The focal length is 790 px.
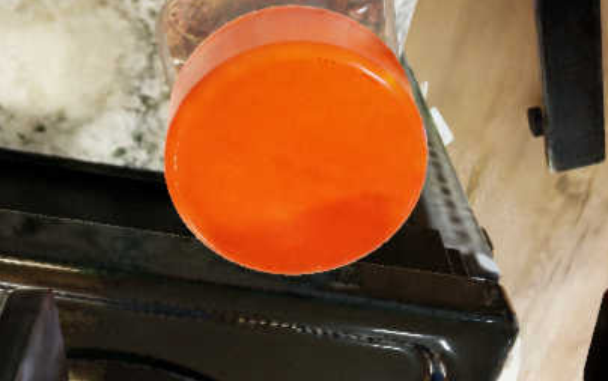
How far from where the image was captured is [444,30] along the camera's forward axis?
1204 mm

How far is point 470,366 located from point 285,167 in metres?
0.181

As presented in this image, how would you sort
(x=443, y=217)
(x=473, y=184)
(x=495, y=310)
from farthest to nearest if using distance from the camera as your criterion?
(x=473, y=184), (x=443, y=217), (x=495, y=310)

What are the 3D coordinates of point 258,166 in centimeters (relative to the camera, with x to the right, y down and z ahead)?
(-1.0, -0.5, 16.4)

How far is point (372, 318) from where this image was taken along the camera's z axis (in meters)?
0.299

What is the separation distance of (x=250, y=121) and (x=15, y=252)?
0.510 feet

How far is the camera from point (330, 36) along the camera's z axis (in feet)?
0.516

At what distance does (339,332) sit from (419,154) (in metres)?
0.152

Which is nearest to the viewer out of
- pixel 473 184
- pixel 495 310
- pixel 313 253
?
pixel 313 253

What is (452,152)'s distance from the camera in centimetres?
131.2

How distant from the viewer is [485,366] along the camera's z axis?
0.315m

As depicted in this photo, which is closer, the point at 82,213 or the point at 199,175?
the point at 199,175

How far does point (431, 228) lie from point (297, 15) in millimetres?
215

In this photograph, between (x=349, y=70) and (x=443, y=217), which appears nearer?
(x=349, y=70)

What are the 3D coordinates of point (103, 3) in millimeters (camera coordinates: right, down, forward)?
(-75, -70, 295)

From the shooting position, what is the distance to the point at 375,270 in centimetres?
31.4

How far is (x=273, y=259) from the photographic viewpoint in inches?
6.97

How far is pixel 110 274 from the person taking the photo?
0.284 m

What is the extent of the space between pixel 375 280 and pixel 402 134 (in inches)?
6.00

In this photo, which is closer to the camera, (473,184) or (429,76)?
(429,76)

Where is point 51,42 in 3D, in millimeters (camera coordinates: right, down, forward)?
(-97, -57, 302)

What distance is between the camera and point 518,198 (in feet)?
4.474

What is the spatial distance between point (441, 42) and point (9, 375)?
1.164 metres
